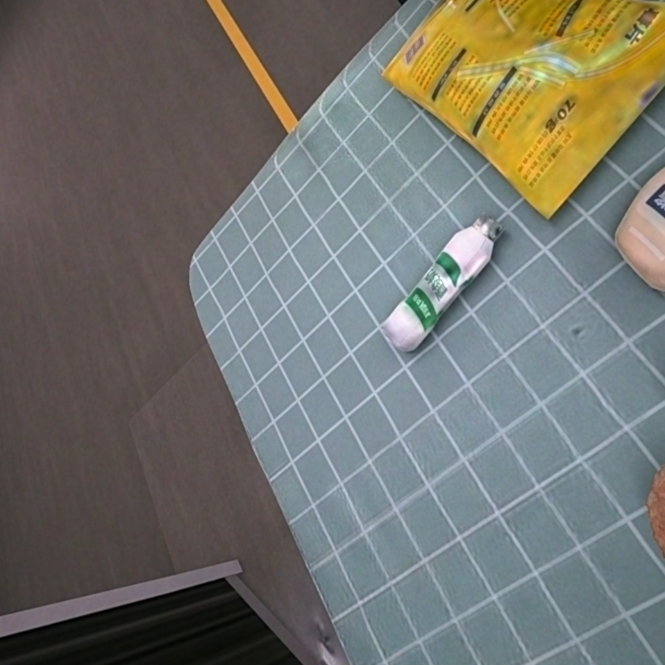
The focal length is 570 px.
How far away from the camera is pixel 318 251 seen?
604 mm

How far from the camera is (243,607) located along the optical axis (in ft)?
4.711

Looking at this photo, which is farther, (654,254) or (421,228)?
(421,228)

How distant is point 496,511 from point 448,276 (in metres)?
0.193

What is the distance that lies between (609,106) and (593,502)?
293 millimetres

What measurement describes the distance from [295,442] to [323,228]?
8.90 inches

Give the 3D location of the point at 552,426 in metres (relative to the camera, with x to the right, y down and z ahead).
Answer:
(0.170, 0.072, 0.439)

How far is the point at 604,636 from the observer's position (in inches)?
15.69

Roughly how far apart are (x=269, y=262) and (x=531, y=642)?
437 mm

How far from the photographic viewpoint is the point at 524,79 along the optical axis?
44.8 centimetres

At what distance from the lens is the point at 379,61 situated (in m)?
0.594

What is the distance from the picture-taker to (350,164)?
59.6 centimetres

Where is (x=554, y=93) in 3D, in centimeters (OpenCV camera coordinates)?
(17.1, -18.5, 43.8)

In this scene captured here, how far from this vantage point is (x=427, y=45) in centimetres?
51.4

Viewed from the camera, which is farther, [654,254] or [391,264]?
[391,264]

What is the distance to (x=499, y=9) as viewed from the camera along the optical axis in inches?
18.48

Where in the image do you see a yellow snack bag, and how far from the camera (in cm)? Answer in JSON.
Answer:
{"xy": [588, 53], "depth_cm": 42.7}

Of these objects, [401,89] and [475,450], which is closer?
[475,450]
